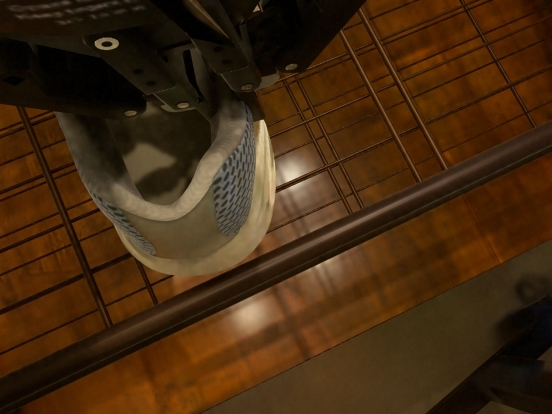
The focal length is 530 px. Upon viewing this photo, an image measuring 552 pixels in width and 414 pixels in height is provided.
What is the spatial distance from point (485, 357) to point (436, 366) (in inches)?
5.36

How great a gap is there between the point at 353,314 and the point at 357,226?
1.085 ft

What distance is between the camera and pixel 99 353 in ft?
0.882

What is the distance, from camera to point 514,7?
0.692 metres

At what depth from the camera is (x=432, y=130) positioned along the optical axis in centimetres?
65.0

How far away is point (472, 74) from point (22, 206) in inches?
22.32

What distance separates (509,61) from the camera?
2.216 feet

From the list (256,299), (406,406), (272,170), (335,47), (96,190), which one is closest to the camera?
(96,190)

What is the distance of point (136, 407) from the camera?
566mm

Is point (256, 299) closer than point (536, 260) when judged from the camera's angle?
Yes

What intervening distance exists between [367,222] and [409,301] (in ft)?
1.134

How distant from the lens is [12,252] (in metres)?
0.593

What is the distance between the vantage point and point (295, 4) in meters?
0.189

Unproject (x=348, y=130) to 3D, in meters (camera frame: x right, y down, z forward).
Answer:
(0.089, -0.094, 0.644)

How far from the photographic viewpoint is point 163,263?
0.248m

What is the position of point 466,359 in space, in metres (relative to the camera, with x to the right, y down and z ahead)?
(0.502, 0.401, 1.367)

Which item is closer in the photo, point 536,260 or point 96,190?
point 96,190
